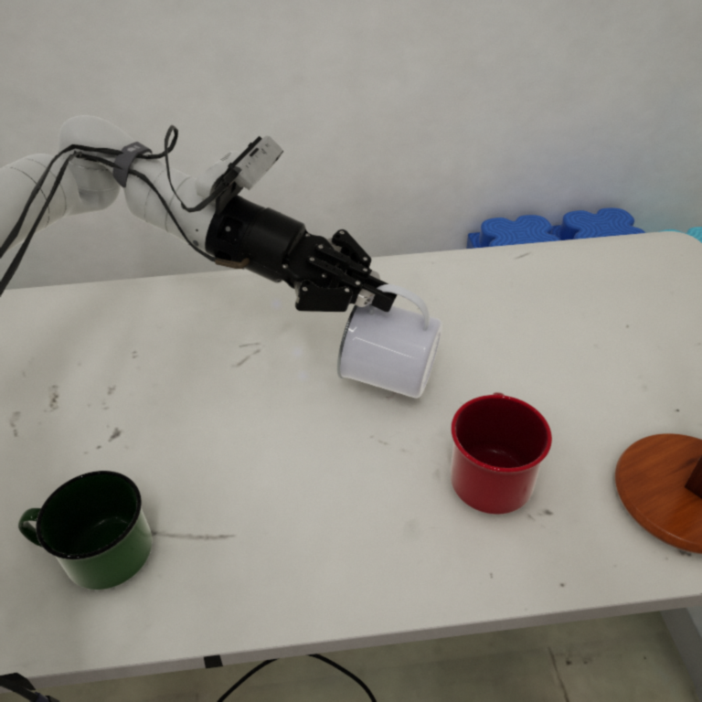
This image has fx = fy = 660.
Prompt: Estimate the real-world distance between the red mug seen at (485, 473) and the spot at (260, 695). Use inches. Number only.
Response: 27.9

Prompt: How much distance separates the camera from the white mug seen at (388, 357) (inches)? Number only.
Response: 29.5

Prompt: how far away is the green mug seen at (75, 524) from the camera in this shot
Use inches. Number only.
Response: 26.9

Prompt: For the red mug seen at (485, 473) and the spot at (296, 424), which is farther from the camera?
Response: spot at (296, 424)

Prompt: What's the camera depth reading for the spot at (367, 208) (inches)? Number only.
Response: 46.6

